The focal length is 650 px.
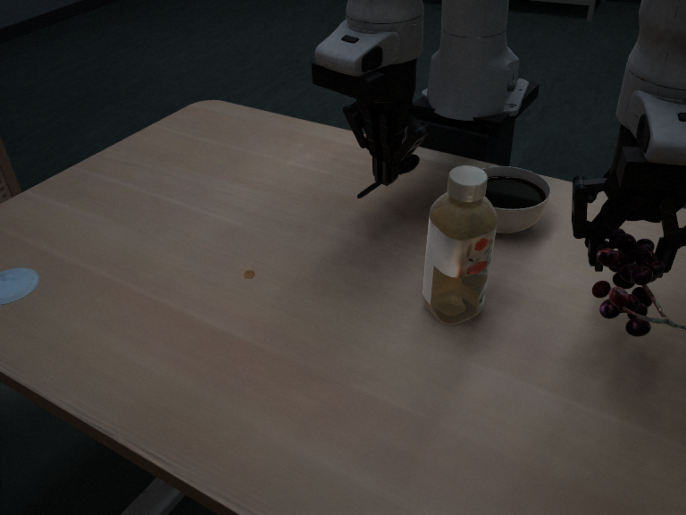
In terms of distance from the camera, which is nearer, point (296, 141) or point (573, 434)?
point (573, 434)

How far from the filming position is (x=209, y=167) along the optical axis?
3.523 feet

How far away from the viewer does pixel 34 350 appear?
0.734m

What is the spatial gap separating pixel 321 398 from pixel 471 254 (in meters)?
0.215

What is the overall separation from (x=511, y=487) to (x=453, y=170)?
1.008 feet

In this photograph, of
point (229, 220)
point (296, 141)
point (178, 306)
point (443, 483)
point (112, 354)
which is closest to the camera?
point (443, 483)

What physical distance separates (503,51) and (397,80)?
1.464ft

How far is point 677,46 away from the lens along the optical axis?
0.494 metres

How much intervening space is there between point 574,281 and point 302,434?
0.394 m

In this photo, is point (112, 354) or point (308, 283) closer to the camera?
point (112, 354)

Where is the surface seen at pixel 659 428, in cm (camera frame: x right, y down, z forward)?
(30.1, 16.3, 61.4)

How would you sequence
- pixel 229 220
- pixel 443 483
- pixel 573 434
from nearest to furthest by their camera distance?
pixel 443 483, pixel 573 434, pixel 229 220

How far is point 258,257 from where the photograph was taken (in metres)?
0.862

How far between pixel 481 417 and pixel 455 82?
2.202ft

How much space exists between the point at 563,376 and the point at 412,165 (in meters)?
0.359

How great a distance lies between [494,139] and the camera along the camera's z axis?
1162 millimetres

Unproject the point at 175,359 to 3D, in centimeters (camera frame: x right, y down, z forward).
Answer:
(-18.5, 11.3, 71.4)

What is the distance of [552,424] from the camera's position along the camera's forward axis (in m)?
0.623

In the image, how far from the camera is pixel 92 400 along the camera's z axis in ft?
2.202

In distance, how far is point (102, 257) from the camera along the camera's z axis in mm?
878

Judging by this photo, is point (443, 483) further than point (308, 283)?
No

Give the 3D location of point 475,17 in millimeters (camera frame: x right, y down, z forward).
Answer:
(215, -389, 1047)

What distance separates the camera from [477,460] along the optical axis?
0.593 metres
